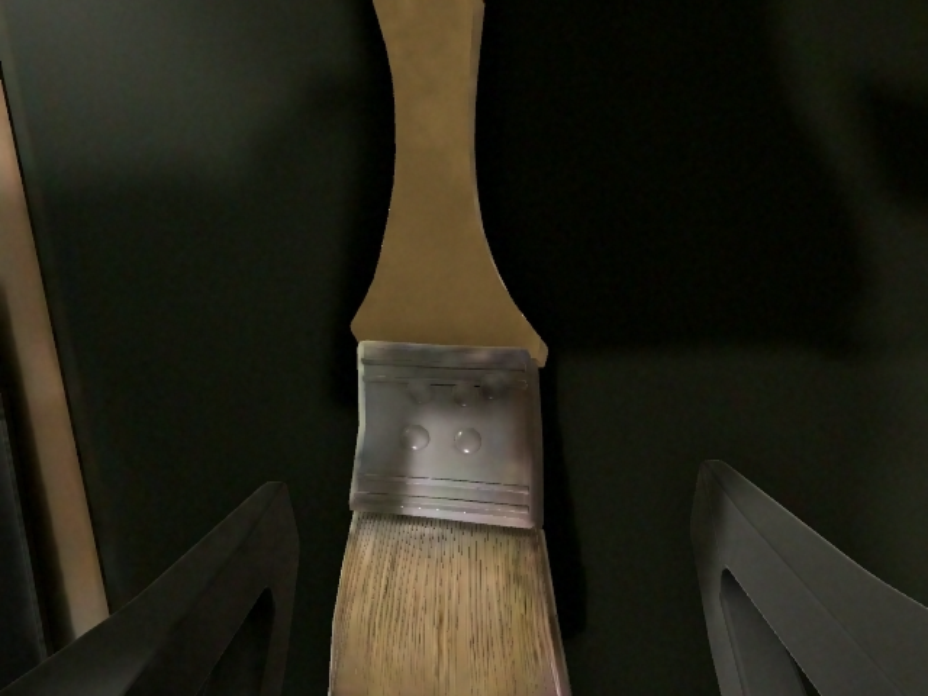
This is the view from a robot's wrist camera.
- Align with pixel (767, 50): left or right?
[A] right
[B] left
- [A]
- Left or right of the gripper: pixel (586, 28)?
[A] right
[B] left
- [A]
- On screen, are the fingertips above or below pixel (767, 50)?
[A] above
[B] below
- [B]
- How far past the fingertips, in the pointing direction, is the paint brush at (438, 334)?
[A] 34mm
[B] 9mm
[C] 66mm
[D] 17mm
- [A]
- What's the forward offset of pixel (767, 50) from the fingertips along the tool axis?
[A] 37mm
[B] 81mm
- [B]
